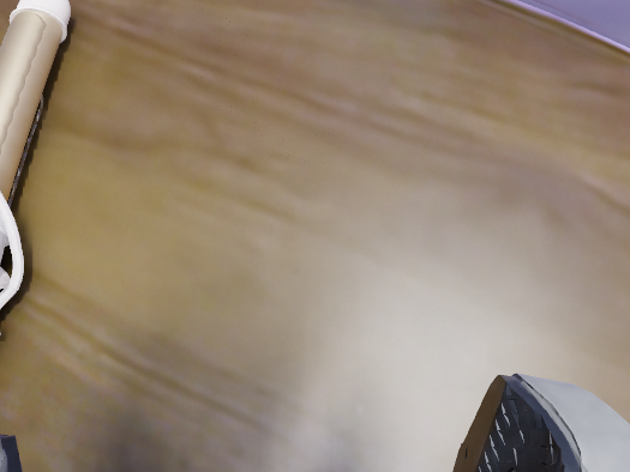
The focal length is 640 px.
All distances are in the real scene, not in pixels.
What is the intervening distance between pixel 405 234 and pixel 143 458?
0.428 feet

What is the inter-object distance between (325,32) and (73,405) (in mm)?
192

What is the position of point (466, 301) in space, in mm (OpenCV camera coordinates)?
(58, 25, 239)

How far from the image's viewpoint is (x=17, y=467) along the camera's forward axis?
0.080 metres

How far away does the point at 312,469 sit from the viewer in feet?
0.720

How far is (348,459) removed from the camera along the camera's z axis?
0.221m

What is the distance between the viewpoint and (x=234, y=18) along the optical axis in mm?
281

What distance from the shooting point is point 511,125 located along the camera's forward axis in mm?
263

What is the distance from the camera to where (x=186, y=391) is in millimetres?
228

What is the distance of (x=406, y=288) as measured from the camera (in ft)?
0.790

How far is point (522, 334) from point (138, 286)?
0.491 feet

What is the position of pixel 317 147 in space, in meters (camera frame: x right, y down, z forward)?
(0.001, -0.036, 0.260)

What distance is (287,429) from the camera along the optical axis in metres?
0.224

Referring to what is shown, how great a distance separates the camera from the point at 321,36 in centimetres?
27.8

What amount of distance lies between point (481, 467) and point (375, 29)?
0.755ft

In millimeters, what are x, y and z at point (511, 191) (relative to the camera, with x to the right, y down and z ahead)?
(81, -17, 253)
